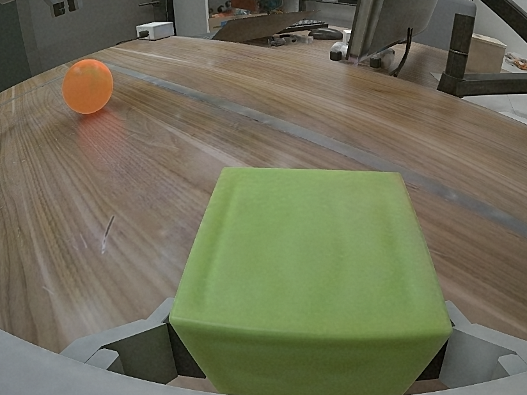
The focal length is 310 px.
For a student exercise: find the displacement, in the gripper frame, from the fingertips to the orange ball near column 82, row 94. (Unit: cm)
Left: 29.3 cm; up: 13.3 cm; forward: 24.6 cm
